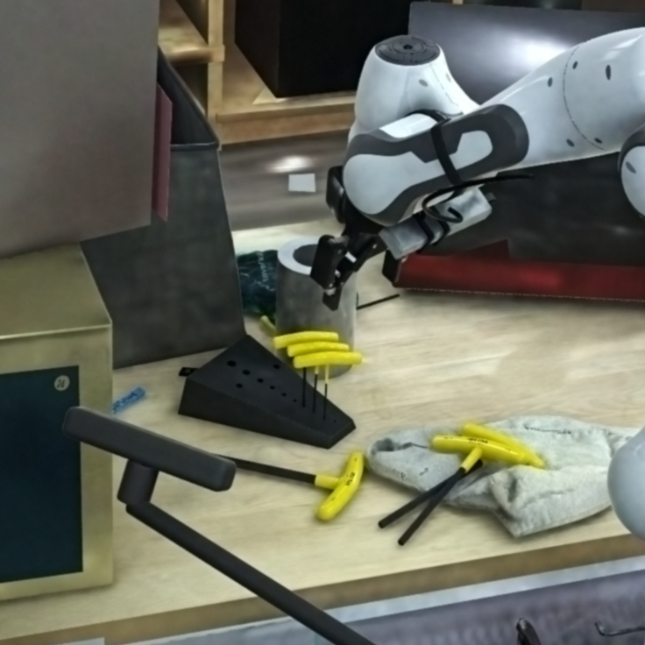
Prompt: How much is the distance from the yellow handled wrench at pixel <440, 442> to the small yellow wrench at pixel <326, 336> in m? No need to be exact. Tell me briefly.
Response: Around 0.2 m, point to point.

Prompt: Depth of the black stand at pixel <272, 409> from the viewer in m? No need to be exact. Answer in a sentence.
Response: The camera is 2.6 m from the black stand at pixel <272, 409>.

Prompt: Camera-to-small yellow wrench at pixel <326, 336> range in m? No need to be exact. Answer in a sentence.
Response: I'd say 2.6 m.

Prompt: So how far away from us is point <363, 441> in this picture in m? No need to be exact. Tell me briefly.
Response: Depth: 2.6 m.

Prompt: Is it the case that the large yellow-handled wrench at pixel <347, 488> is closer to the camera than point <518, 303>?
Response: Yes.

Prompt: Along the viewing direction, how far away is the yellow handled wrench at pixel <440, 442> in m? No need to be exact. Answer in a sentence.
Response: It's roughly 2.6 m from the lens.

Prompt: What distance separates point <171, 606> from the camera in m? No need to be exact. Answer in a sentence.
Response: That's 2.3 m.

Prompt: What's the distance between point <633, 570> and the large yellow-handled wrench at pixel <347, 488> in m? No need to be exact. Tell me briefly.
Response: Roughly 0.3 m in a straight line.

